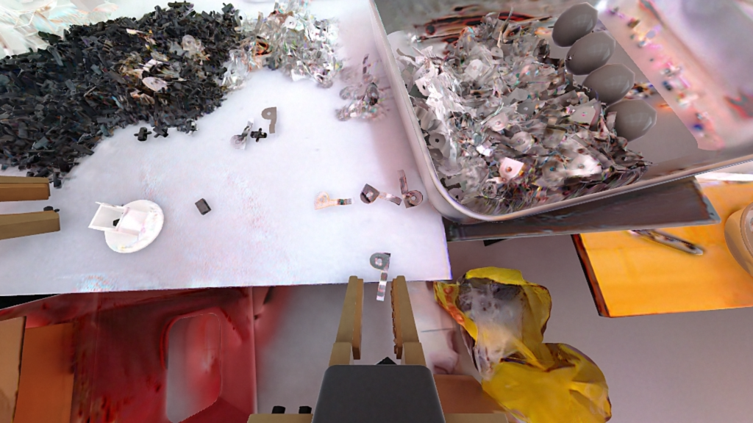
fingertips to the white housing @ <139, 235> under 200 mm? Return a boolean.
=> true
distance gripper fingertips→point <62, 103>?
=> 247 mm
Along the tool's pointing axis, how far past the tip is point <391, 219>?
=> 33 mm
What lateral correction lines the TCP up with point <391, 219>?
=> right: 9 mm
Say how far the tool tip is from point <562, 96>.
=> 175 mm
